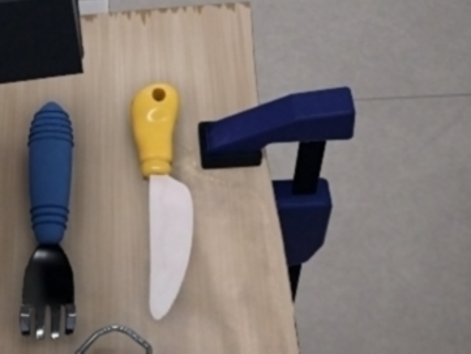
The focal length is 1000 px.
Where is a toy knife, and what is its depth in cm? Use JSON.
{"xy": [153, 129], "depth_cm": 53.7}
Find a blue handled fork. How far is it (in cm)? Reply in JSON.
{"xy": [50, 269], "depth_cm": 50.0}
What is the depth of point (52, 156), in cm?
52.1
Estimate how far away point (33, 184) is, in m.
0.514
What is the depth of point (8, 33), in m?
0.240
